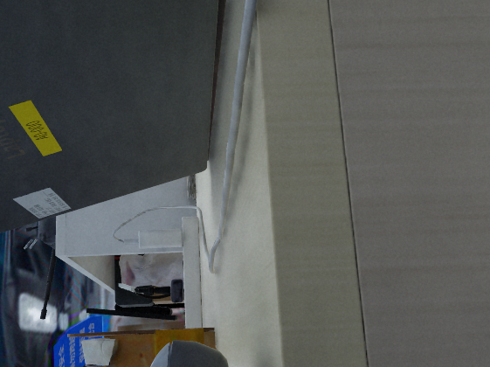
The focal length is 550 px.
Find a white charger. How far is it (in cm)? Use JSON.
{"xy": [153, 235], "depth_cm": 84.7}
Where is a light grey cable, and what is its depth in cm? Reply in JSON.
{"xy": [246, 29], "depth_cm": 18.7}
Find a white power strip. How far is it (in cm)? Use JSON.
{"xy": [189, 261], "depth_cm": 85.2}
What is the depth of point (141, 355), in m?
0.50
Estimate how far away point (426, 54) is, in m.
0.18
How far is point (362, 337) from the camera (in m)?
0.16
